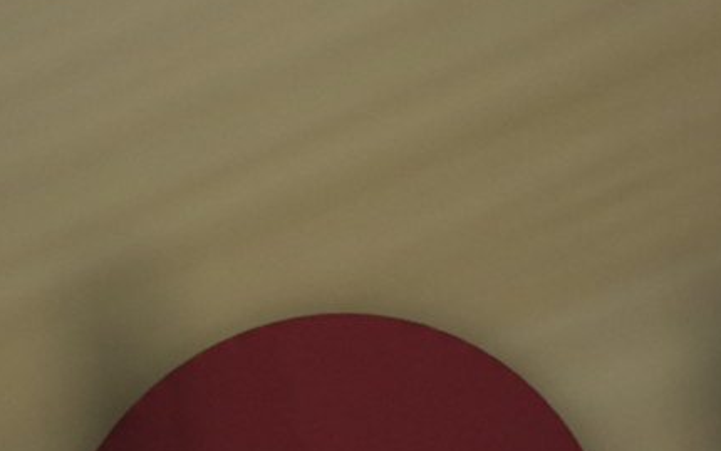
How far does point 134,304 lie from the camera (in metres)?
0.260

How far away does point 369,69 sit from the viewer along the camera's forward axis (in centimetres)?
26.9

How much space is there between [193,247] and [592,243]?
0.070 metres

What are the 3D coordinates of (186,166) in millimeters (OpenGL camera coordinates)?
(-32, 11, -269)

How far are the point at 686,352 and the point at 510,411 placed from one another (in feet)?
0.098

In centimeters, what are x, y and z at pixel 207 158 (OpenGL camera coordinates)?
(-2.8, 1.2, -26.8)

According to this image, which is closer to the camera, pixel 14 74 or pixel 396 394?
pixel 396 394

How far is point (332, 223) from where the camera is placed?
0.259 metres

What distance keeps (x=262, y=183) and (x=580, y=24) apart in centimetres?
6.4

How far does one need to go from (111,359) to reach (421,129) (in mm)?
68

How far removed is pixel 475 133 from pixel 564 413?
0.172ft

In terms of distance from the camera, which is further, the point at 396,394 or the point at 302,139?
the point at 302,139

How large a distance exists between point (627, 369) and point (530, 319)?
18 mm

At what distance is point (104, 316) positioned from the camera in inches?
10.26

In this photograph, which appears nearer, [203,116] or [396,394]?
[396,394]

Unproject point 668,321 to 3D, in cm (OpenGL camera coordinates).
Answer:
(5.0, -1.5, -24.2)

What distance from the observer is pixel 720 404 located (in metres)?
0.236

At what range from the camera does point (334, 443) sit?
0.241 m

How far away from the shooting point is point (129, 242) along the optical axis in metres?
0.265

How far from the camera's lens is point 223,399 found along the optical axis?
0.811ft

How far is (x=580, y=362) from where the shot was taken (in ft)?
0.796
